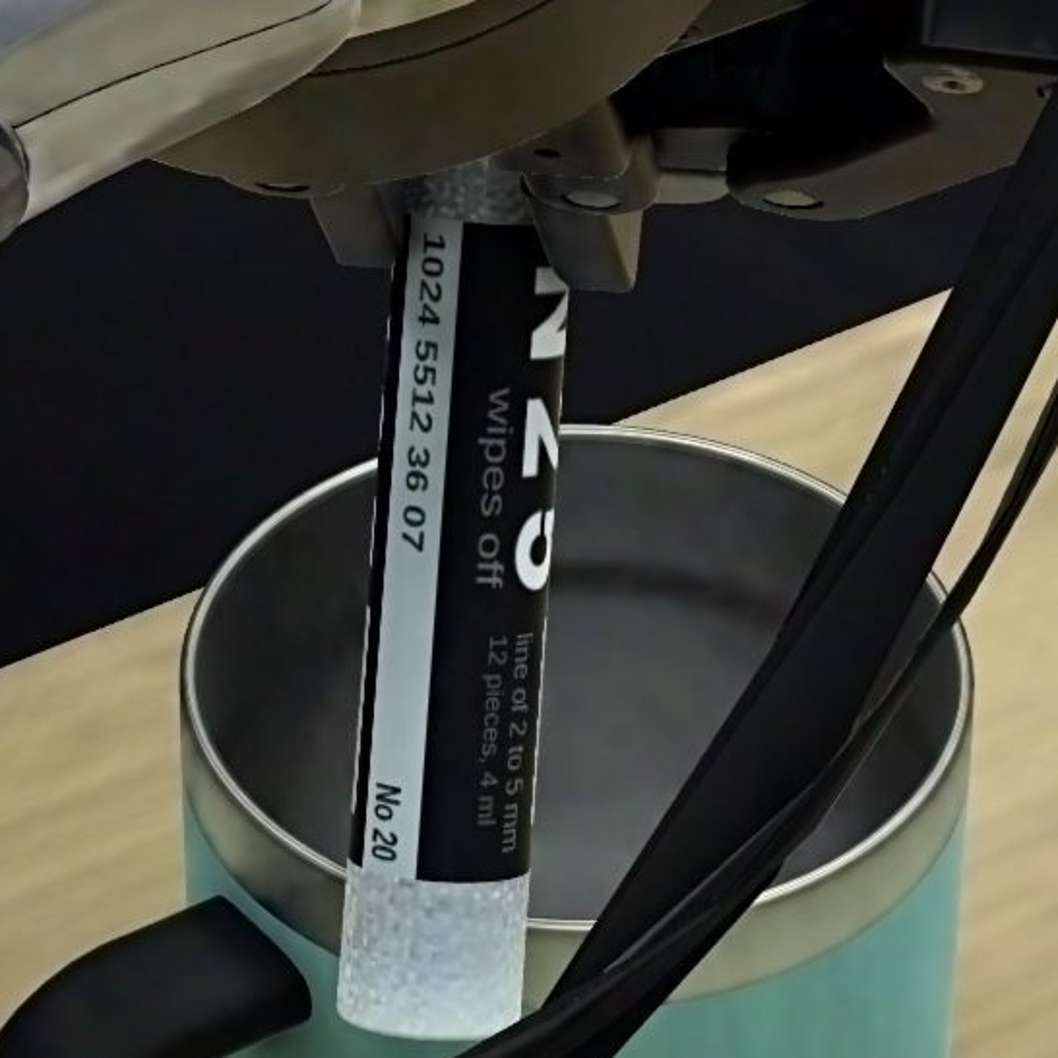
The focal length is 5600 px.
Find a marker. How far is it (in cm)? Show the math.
Position in the image: (427, 861)
Edges: (368, 593), (548, 605)
Span in pixels = √((548 − 368)² + (605 − 593)²) = 180 px
Actual span ≈ 1.8 cm
Depth = focal length × actual span ÷ span in pixels = 5600 × 1.8 ÷ 180 = 56.0 cm
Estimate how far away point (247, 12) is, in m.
0.341
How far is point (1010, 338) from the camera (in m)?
0.367
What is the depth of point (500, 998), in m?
0.555
